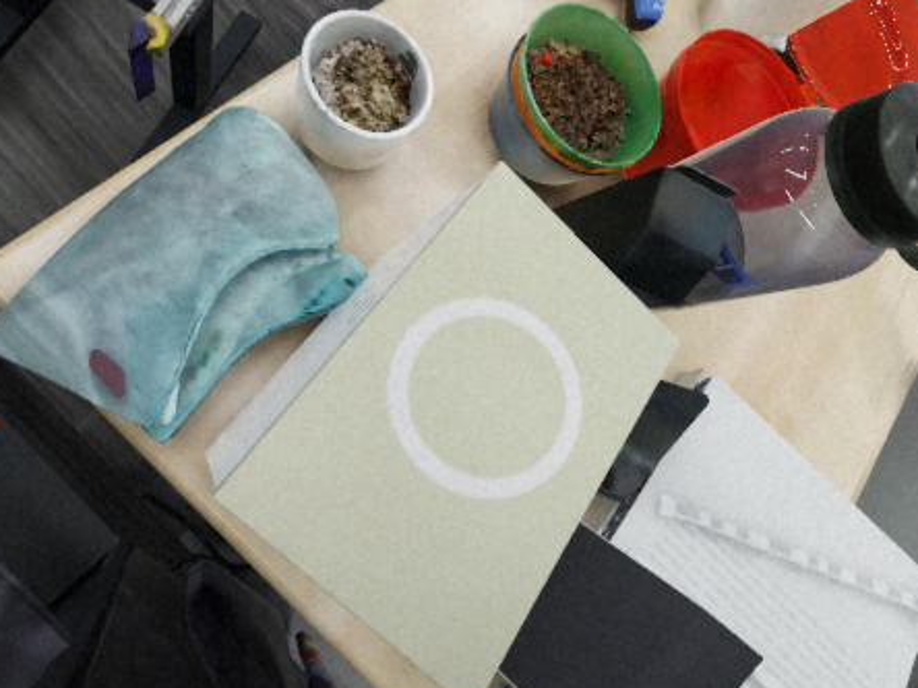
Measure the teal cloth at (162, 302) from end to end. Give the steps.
Physical size ≈ 17.8 cm
Edges: (60, 384), (320, 176)
Size in pixels = √((320 - 60)² + (384 - 176)²) = 333 px
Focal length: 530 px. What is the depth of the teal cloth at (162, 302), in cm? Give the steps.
Distance from the camera = focal length · physical size / size in pixels = 530 · 17.8 / 333 = 28.3 cm
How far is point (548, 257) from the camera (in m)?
0.21
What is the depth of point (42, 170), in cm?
122.2
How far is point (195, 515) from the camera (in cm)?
122.6
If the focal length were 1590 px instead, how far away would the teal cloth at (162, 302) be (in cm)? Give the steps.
Distance from the camera = focal length · physical size / size in pixels = 1590 · 17.8 / 333 = 85.0 cm
